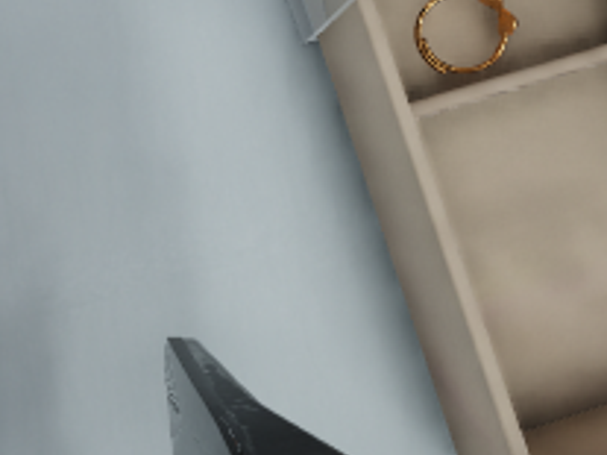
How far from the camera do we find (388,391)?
21.6 cm

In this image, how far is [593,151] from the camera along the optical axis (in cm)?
22.9

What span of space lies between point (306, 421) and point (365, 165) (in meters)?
0.07

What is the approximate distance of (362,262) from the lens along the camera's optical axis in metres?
0.22

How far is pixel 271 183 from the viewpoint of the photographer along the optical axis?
0.21 metres

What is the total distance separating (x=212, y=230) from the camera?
0.20m

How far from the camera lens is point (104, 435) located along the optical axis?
0.19 meters

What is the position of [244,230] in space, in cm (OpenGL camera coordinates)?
(-1.6, -0.1, -20.7)

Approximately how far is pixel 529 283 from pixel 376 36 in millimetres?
77

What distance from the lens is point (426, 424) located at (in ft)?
0.72

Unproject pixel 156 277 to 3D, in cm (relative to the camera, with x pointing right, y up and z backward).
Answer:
(-3.7, -1.2, -19.9)

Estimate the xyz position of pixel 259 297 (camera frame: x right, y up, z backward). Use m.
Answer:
(-0.012, -0.017, -0.207)

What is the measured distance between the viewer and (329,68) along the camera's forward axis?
211mm

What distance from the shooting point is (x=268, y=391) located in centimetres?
20.7
